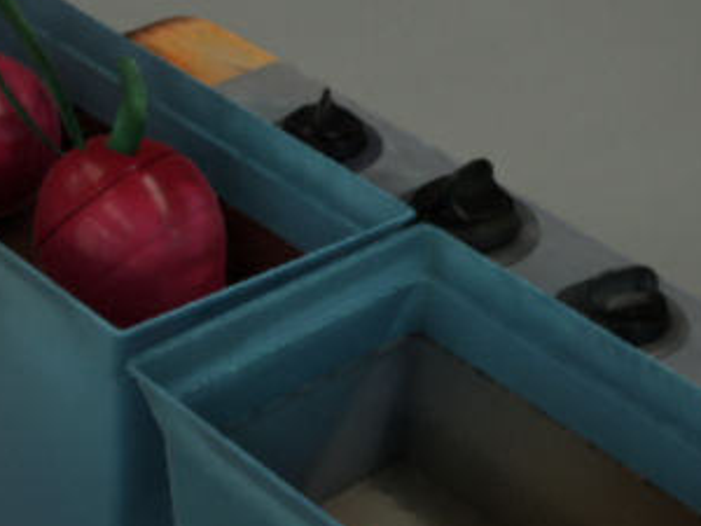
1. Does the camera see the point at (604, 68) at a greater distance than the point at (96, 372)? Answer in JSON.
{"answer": true}
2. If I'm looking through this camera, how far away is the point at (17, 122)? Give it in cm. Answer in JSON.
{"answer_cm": 60}
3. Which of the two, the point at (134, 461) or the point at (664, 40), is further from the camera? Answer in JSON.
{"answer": "point at (664, 40)"}
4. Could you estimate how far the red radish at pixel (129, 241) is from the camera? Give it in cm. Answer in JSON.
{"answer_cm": 55}
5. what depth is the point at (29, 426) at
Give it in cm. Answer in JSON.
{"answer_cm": 55}
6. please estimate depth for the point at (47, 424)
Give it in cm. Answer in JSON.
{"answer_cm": 55}
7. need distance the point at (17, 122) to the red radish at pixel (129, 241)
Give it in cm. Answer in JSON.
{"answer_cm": 7}
